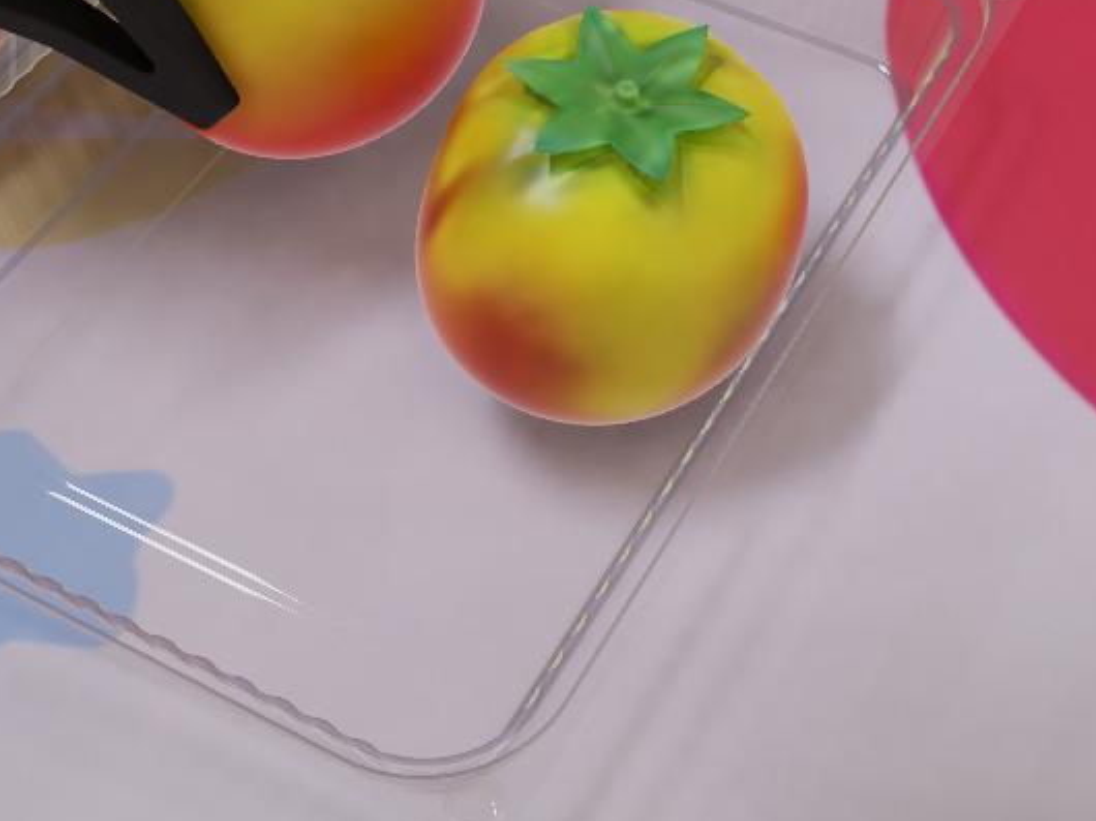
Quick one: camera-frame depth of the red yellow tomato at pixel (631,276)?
I'd say 344mm.
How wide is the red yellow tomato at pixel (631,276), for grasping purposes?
roughly 66mm
